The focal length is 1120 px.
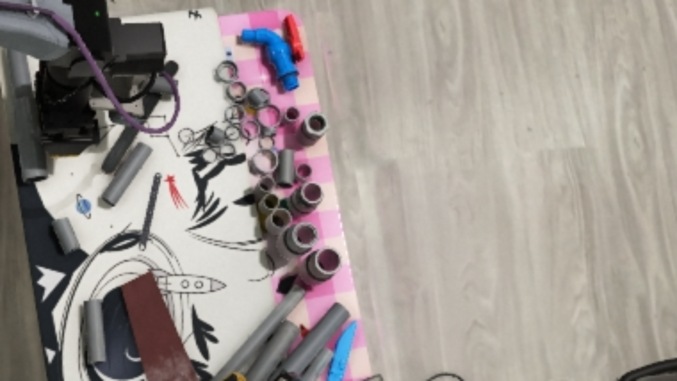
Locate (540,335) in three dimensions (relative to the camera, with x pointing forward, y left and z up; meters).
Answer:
(1.838, -0.325, -0.235)

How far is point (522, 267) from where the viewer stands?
1.86m

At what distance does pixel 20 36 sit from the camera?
3.597 ft

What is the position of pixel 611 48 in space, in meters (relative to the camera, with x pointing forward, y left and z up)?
(1.985, -0.472, 0.246)

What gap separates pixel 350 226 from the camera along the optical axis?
180.5cm

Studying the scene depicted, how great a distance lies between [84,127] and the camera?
1331 mm

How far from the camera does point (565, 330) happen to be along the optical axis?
6.068 feet

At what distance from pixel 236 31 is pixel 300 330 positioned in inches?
16.30

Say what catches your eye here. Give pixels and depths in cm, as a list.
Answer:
- reddish-brown sheet (152,317): 140.2 cm
- long grey pipe (296,358): 141.1 cm

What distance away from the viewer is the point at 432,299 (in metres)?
1.81

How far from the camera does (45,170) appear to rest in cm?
138.7

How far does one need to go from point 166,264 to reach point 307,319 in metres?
0.20

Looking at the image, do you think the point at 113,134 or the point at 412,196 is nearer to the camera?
the point at 113,134

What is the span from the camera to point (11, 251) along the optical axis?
1.67 m

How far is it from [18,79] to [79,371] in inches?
14.87

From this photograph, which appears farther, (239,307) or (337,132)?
(337,132)

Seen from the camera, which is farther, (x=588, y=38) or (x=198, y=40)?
(x=588, y=38)

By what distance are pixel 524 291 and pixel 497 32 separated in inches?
17.50
